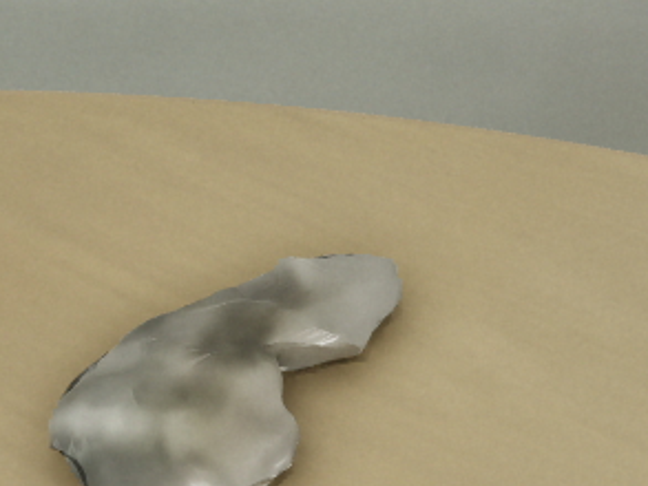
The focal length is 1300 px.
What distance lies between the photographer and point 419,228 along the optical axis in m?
0.256

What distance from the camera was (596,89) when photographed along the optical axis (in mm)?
612

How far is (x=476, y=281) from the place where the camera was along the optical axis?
0.244m

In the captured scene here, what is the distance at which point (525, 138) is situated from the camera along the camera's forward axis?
283 millimetres

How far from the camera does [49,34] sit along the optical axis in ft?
1.645

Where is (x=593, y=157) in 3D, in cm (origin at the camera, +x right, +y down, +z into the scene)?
(5.7, -1.8, 27.8)

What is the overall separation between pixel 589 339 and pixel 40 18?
32.3 cm

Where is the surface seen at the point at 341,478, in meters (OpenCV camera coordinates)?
(0.003, 0.037, 0.204)

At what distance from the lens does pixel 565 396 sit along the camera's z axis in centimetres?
22.1

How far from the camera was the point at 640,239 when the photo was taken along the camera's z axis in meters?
0.256

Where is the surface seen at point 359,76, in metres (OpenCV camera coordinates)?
(0.015, -0.072, 0.562)

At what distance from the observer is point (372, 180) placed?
0.268m

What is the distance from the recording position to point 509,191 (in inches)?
10.52

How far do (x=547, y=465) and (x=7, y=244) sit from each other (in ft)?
0.357

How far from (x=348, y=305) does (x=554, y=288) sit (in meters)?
0.042

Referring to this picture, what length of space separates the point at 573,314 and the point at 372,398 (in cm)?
4.4
